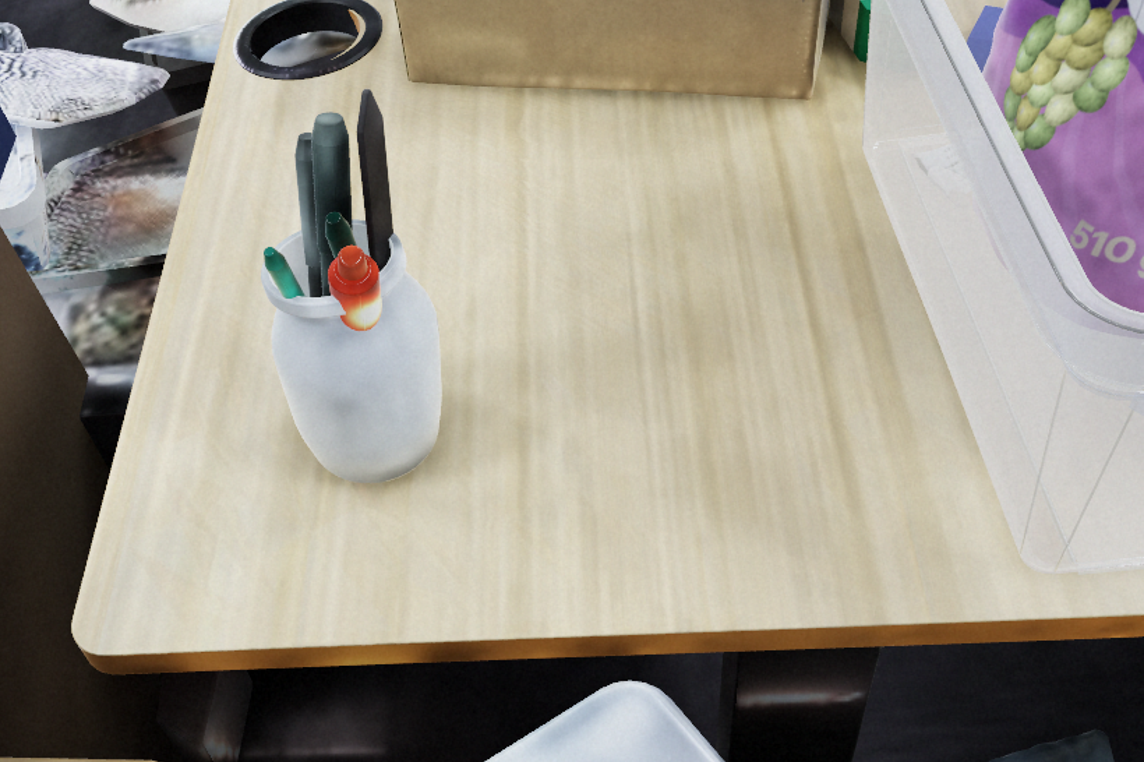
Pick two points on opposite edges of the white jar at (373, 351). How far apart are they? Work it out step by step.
Actual size: about 6.8 cm
Opposite edges: (276, 366), (439, 341)
Apparent size = sqrt((439 - 276)^2 + (366 - 341)^2) = 165 px
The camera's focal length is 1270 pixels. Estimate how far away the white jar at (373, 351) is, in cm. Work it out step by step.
Depth = focal length * actual size / apparent size = 1270 * 6.8 / 165 = 52.3 cm
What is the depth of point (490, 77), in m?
0.732
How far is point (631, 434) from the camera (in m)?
0.559
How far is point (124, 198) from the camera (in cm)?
146.0
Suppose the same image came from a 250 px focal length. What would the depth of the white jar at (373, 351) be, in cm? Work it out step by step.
Depth = focal length * actual size / apparent size = 250 * 6.8 / 165 = 10.3 cm
